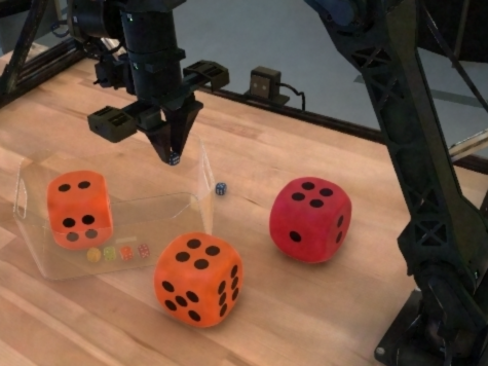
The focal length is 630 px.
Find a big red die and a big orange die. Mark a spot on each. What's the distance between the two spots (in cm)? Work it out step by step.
Big red die: at (318, 211), depth ≈ 77.0 cm
Big orange die: at (189, 269), depth ≈ 71.2 cm
Difference in the image plane ≈ 17.1 cm
Depth difference = 77.0 - 71.2 = 5.8 cm
Total distance = √(difference in the image plane² + depth difference²) = √(17.1² + 5.8²) = 18.1 cm
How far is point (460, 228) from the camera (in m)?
0.578
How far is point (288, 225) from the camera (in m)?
0.793
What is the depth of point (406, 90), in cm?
53.2
